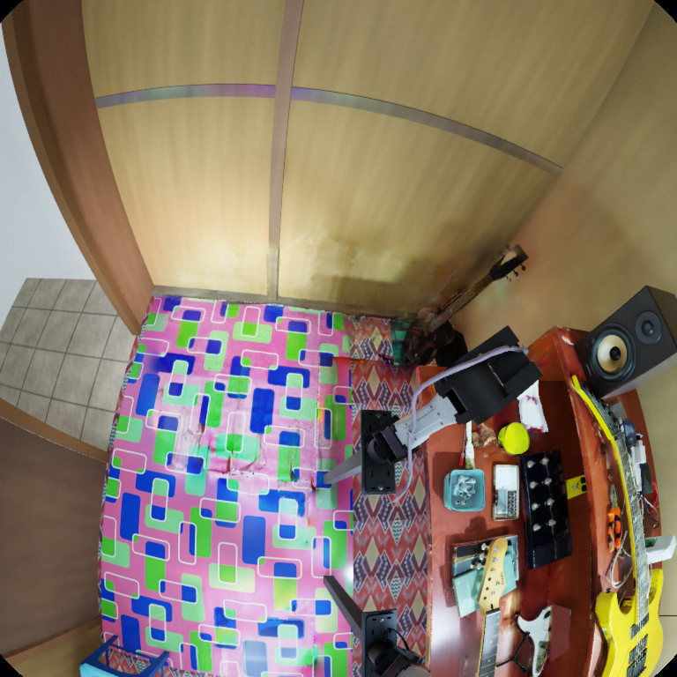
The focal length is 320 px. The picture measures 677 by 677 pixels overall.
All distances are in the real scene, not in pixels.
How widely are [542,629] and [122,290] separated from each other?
86.04 inches

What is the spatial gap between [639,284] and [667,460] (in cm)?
54.9

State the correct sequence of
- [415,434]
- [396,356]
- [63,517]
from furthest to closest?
[396,356] → [63,517] → [415,434]

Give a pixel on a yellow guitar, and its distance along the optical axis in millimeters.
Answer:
[614,432], 500 millimeters

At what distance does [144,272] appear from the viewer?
1601 millimetres

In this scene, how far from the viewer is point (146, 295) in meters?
1.679

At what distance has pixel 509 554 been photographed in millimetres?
596

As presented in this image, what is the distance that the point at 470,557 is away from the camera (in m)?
0.597

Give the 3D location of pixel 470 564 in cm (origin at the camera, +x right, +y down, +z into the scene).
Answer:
(31.7, 54.4, 58.7)

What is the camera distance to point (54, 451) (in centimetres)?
82.7

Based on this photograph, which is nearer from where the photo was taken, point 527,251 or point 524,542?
point 524,542

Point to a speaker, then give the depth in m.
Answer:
(619,346), 0.541 m

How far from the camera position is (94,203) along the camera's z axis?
0.983 meters

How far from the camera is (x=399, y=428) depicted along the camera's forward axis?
579 millimetres

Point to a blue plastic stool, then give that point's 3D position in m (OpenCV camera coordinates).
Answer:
(164, 655), at (-0.799, 1.454, 0.776)

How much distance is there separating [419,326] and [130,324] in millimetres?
1606

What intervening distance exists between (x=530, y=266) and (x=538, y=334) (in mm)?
323

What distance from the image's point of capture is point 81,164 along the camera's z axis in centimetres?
81.7

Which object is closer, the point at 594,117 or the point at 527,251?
the point at 594,117

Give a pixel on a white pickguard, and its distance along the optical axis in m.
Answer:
(545, 634), 0.483 m

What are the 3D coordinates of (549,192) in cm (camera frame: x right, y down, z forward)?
(94.1, -65.1, 110.2)
